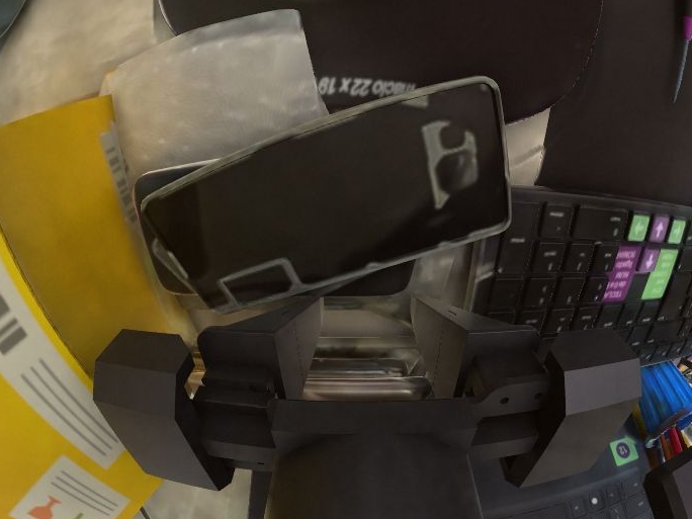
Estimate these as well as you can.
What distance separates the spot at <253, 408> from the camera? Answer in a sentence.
Relative to the camera, the spot at <253, 408> sits at a depth of 3.9 in.
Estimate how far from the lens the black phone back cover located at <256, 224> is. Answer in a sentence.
The black phone back cover located at <256, 224> sits 5.0 in from the camera.
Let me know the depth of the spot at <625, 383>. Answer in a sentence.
The distance from the camera to the spot at <625, 383> is 2.9 in.
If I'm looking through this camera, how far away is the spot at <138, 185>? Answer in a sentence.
The spot at <138, 185> has a depth from the camera of 5.0 in.
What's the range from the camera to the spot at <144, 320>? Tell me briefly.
The depth at the spot at <144, 320> is 5.6 in.
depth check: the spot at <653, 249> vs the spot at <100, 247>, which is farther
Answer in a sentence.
Of the spot at <653, 249> and the spot at <100, 247>, the more remote from the camera is the spot at <653, 249>.
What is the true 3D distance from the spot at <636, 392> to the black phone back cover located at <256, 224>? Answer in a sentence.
distance from the spot at <636, 392> to the black phone back cover located at <256, 224> is roughly 5.9 in
